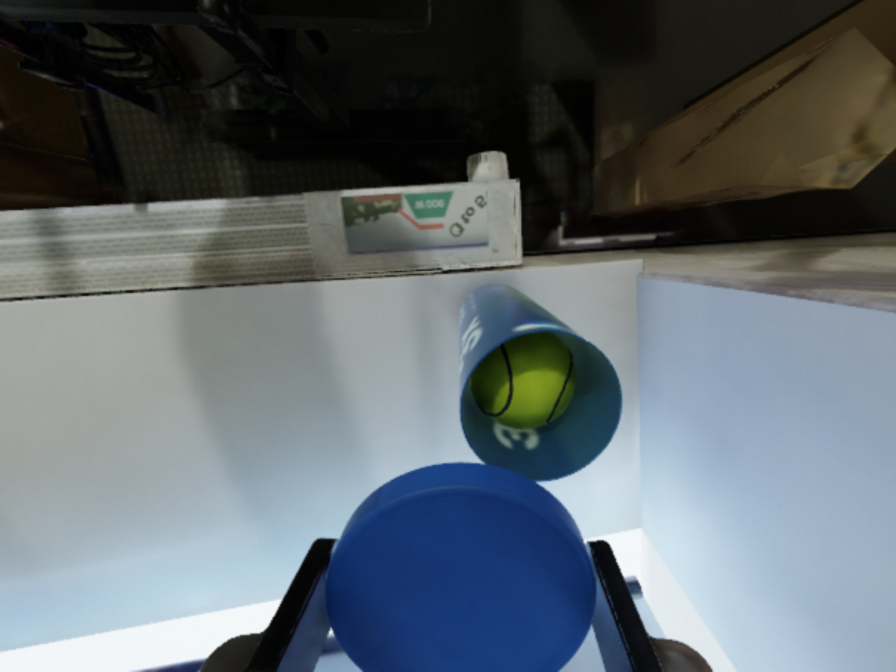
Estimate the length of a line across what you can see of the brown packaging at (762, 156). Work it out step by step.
Actual size ≈ 16.3 cm
Endpoints: (728, 91), (781, 193)
Apparent size = √((781 − 728)² + (193 − 91)²) = 115 px
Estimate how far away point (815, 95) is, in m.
0.396
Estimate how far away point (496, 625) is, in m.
0.103
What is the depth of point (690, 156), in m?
0.611
